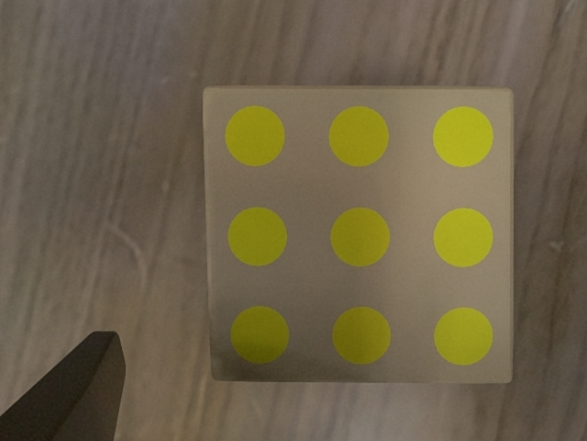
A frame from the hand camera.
3D dist the patterned cube located at 352,268 to point 480,370 ... 31 millimetres
point 480,370 depth (from camera) ... 106 millimetres
proximity winner the patterned cube located at 352,268 vs point 575,273 ... the patterned cube located at 352,268
nearer to lens (point 464,229 / point 583,237) ... point 464,229
point 399,29 camera distance ... 158 millimetres
range to point 339,417 ... 165 millimetres
measured depth of point 584,310 ... 162 millimetres
